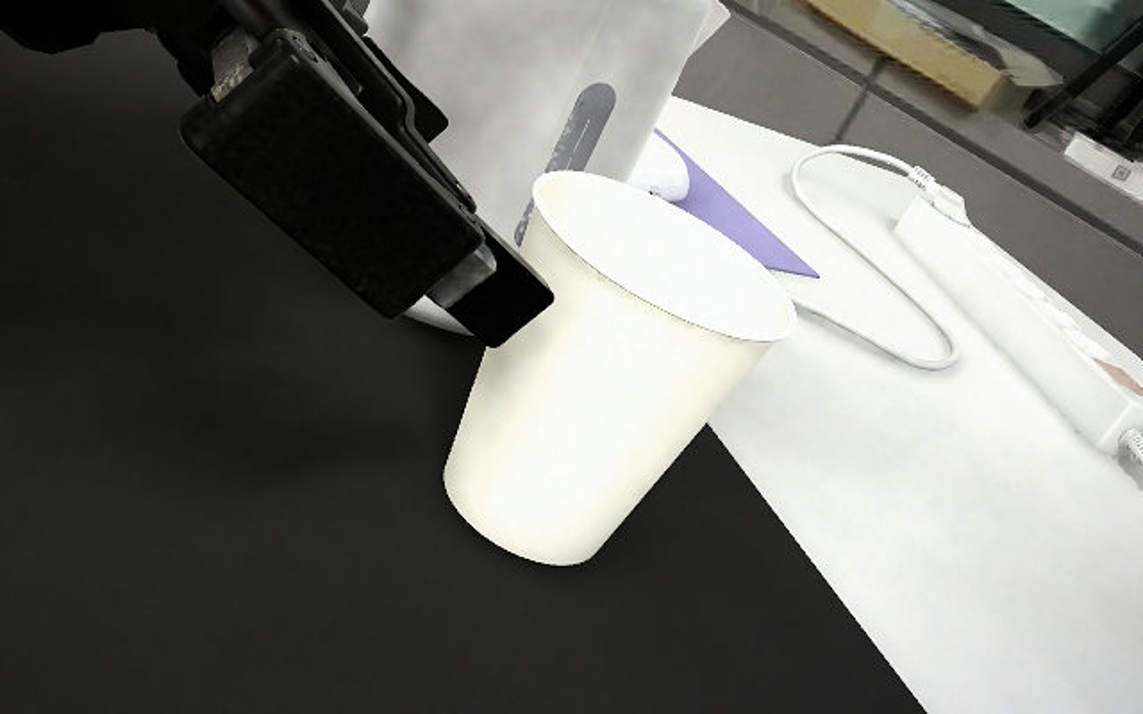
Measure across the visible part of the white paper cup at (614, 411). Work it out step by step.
Actual size: about 12.6 cm
Endpoints: (567, 563), (679, 209)
Apparent size = sqrt((679 - 567)^2 + (563 - 209)^2) = 371 px
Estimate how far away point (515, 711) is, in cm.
32.7
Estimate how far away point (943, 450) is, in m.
0.670
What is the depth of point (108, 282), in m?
0.408
